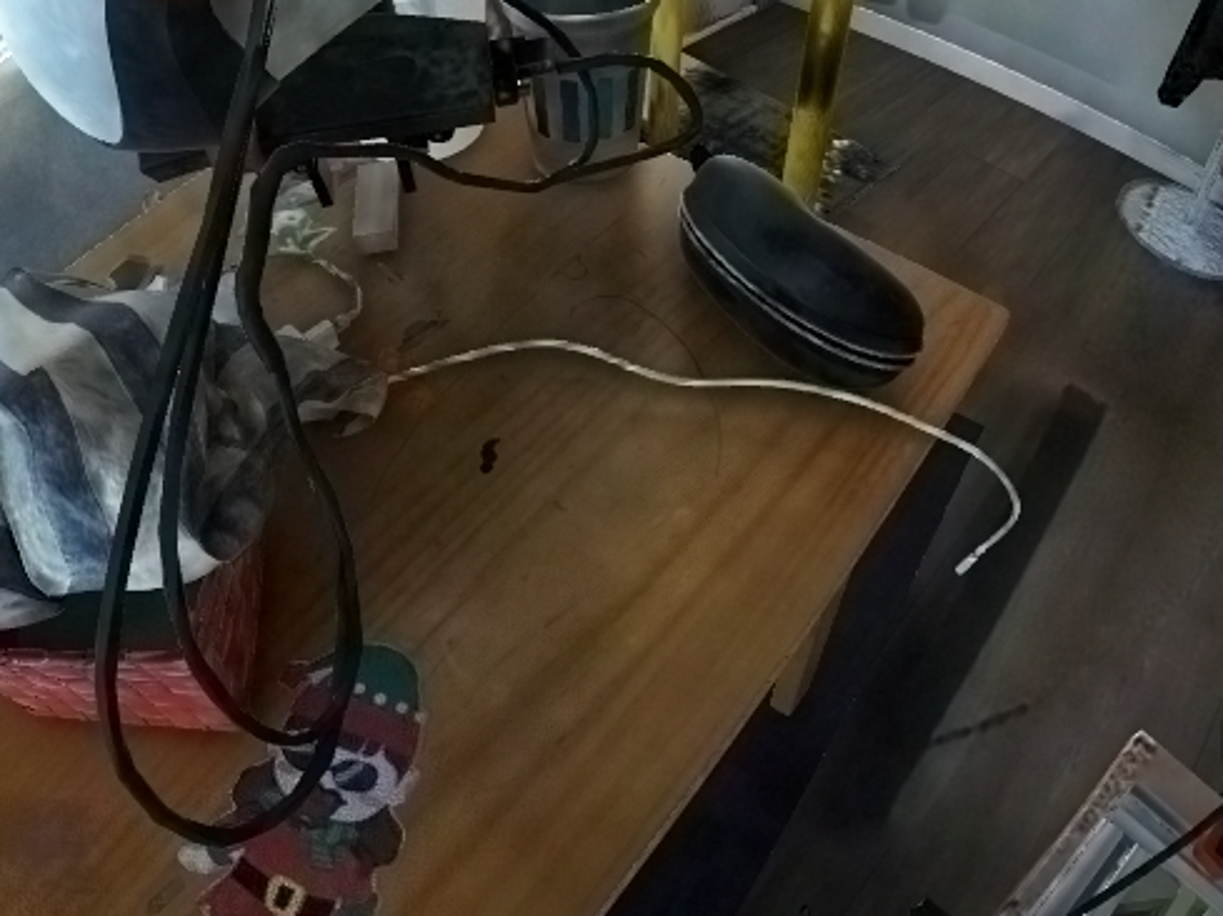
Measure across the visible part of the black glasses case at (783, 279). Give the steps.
Physical size: about 6.7 cm
Edge pixels: (742, 330), (828, 225)
Size in pixels = sqrt((828 - 742)^2 + (330 - 225)^2) = 136 px
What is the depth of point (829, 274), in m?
0.414
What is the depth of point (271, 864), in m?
0.301
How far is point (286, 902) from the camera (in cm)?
29.3
